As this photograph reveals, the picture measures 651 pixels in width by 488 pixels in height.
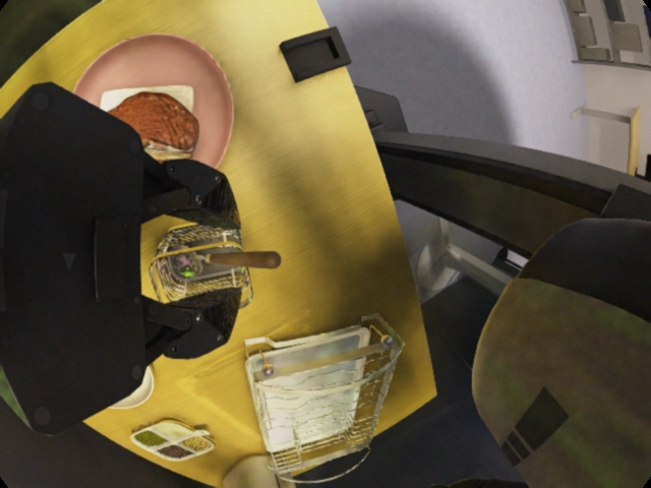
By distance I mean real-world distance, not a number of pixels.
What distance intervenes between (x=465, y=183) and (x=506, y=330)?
326 millimetres

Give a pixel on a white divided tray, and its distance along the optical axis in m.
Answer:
(159, 422), 0.401 m

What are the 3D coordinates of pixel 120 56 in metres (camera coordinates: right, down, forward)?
(-0.235, -0.216, 0.202)

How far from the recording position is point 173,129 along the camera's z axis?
0.796 ft

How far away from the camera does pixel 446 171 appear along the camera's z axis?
433 mm

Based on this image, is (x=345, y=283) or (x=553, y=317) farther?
(x=345, y=283)

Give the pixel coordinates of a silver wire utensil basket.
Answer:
(201, 244)

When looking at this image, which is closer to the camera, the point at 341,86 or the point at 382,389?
the point at 341,86

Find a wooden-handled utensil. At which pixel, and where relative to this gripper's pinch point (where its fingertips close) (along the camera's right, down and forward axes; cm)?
(258, 260), offset (1.2, 0.3, 2.4)

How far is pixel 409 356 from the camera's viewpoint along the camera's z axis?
613 mm

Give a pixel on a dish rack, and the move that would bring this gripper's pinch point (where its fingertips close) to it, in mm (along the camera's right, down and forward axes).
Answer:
[390, 342], offset (173, 151, 230)

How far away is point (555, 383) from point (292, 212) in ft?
1.123

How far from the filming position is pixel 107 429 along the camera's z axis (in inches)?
15.00

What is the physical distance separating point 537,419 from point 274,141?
0.371 metres

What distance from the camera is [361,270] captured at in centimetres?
45.3

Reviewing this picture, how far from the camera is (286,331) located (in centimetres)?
44.5

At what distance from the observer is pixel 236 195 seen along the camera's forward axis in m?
0.335

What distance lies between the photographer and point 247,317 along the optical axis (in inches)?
16.02

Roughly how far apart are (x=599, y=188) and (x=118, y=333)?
39.9cm

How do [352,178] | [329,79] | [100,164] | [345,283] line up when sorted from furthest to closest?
[345,283] → [352,178] → [329,79] → [100,164]

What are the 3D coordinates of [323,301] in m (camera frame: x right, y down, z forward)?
(-0.003, 0.095, 0.449)
